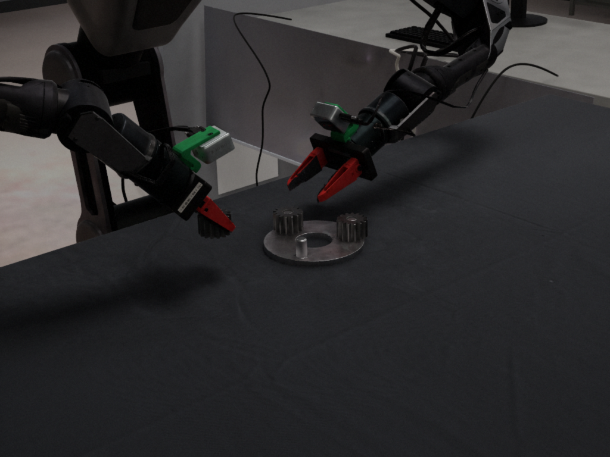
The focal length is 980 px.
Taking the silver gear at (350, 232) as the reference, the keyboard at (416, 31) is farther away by 1.77 metres.
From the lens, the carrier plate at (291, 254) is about 1.30 metres away.
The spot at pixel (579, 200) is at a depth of 1.47 metres.
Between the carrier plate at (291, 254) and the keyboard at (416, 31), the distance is 1.95 metres.
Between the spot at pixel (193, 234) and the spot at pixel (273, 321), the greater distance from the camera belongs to the spot at pixel (193, 234).
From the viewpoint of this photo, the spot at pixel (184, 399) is 1.00 metres away.
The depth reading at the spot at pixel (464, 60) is 1.52 metres.
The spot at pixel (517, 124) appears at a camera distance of 1.83 metres.
